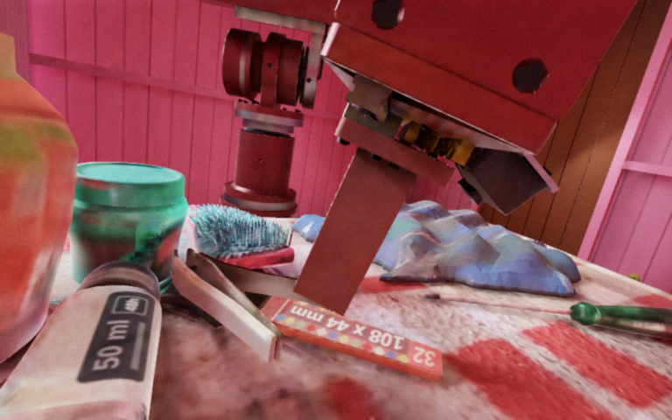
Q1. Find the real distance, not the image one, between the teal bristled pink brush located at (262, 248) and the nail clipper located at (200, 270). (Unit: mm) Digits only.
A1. 87

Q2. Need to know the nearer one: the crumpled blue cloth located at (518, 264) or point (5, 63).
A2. point (5, 63)

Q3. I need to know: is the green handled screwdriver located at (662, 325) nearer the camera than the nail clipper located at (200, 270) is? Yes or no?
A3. no

